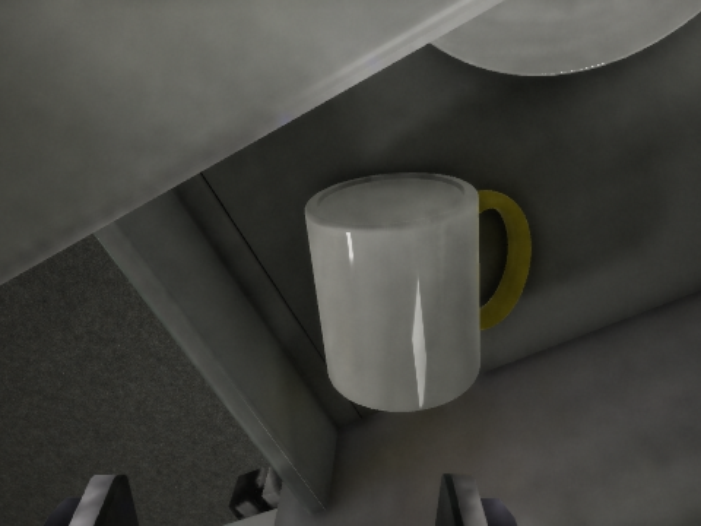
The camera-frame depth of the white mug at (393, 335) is 24.5 cm.
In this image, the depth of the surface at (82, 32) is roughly 8.7 cm.
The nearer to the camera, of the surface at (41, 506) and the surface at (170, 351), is the surface at (170, 351).
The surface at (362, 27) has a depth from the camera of 8.5 cm.
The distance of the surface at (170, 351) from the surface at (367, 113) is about 105.0 cm.
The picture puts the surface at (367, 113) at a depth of 28.4 cm.
